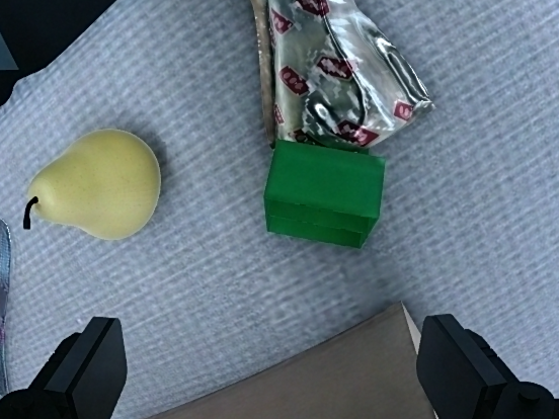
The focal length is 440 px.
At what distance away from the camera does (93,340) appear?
99 mm

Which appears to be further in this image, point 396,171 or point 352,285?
point 352,285

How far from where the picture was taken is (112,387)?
0.346 feet

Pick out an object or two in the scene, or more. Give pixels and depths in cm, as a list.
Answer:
- green box [314, 201]: 23.7 cm
- silver knife [5, 264]: 35.4 cm
- yellow fruit [109, 187]: 24.7 cm

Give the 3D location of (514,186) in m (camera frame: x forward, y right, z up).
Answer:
(0.280, 0.164, 0.013)

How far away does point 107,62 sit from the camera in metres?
0.291

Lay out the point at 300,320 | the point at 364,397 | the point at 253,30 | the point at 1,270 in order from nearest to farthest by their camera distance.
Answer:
the point at 364,397, the point at 253,30, the point at 300,320, the point at 1,270

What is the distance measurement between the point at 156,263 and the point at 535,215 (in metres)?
0.284

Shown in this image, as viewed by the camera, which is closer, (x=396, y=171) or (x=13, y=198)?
(x=396, y=171)

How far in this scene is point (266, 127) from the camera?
0.274m

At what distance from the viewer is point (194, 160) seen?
0.304m

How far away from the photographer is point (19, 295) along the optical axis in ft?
1.195

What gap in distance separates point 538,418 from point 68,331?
1.279 ft

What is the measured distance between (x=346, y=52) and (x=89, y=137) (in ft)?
0.546

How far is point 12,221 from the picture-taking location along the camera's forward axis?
34.2cm

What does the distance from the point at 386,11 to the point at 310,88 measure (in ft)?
0.255

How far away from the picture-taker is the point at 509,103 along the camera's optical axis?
10.44 inches

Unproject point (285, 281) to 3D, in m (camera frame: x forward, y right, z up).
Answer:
(0.321, 0.004, -0.053)
